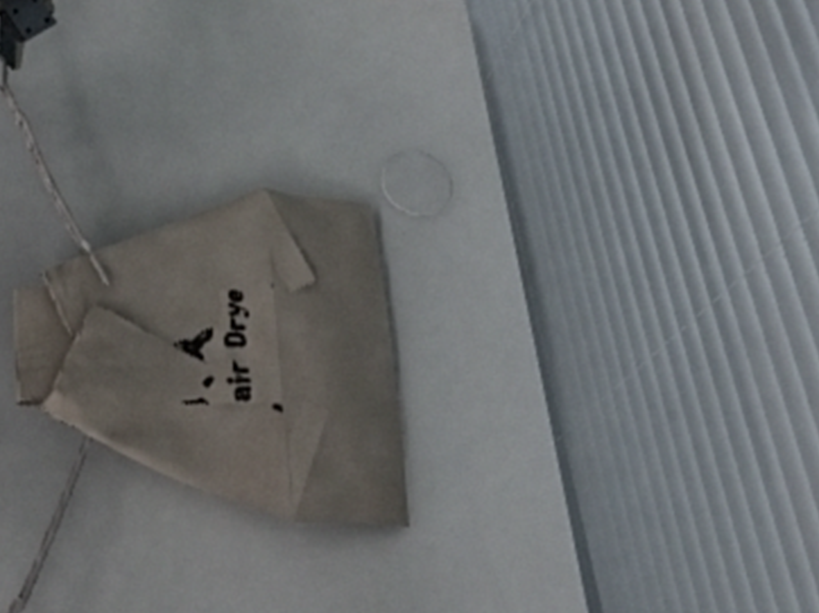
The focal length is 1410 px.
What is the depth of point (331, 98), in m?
1.212
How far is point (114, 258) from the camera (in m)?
1.027
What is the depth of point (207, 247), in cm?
105.9
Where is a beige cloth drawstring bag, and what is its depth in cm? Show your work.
Position in the image: (209, 322)
Edges: (15, 349), (393, 352)
Span in pixels = √((393 − 15)² + (352 − 349)²) = 378 px
Real span ≈ 28.7 cm
Depth = focal length × real span ÷ span in pixels = 1410 × 28.7 ÷ 378 = 107.1 cm
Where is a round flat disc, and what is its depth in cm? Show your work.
Position in the image: (410, 179)
Edges: (391, 158), (443, 210)
Span in pixels = √((443 − 391)² + (210 − 158)²) = 74 px
Real span ≈ 6.2 cm
Depth = focal length × real span ÷ span in pixels = 1410 × 6.2 ÷ 74 = 118.1 cm
